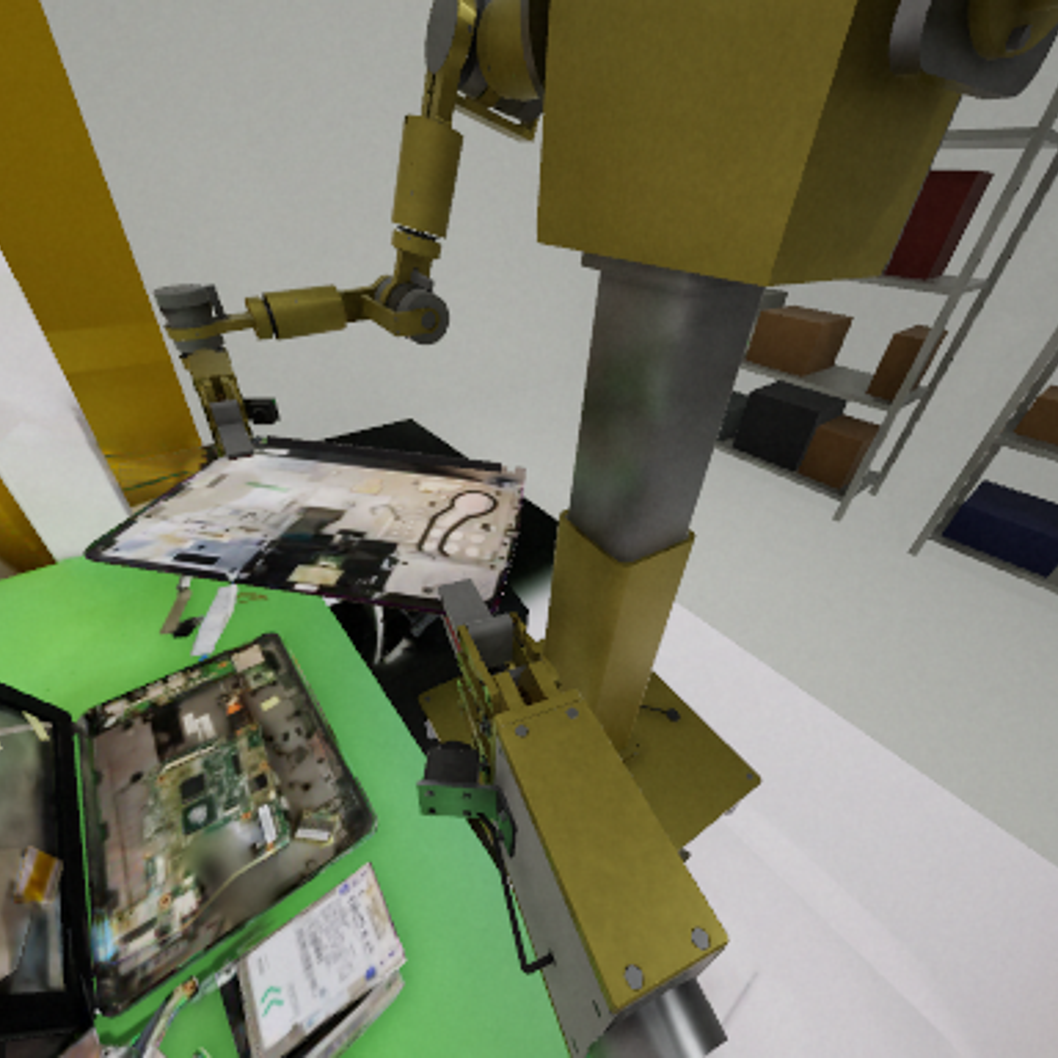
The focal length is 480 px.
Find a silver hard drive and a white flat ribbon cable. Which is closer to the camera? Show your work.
Silver hard drive: pixel (320, 1009), depth ≈ 30.8 cm
White flat ribbon cable: pixel (224, 599), depth ≈ 61.7 cm
Comparison: 30.8 < 61.7
Closer: silver hard drive
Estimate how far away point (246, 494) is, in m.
0.401
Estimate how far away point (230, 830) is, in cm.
39.2
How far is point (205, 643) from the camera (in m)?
0.558
